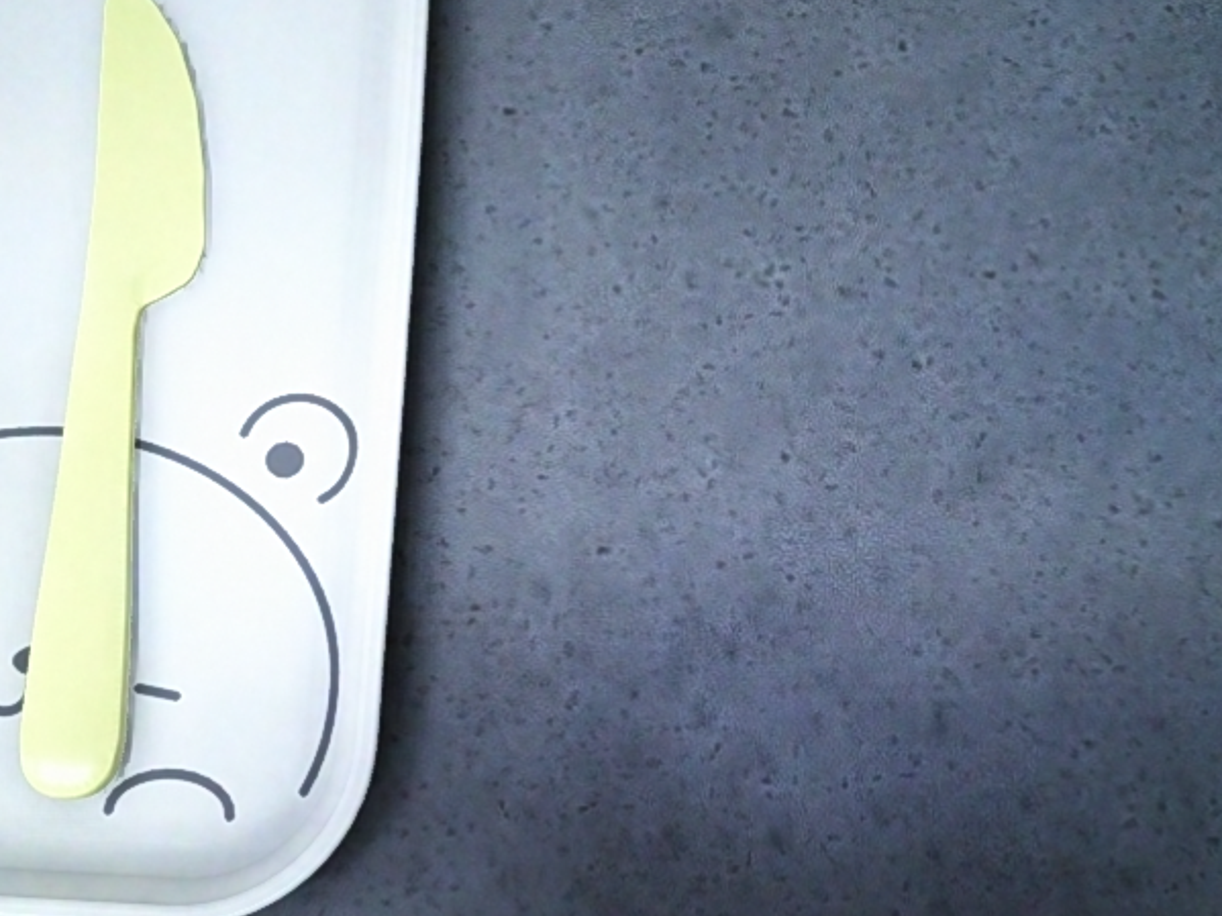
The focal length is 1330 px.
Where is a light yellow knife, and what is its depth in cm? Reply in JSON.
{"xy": [66, 670], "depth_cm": 24.3}
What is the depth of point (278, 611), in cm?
25.1
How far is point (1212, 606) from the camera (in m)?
0.253
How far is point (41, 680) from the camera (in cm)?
24.3
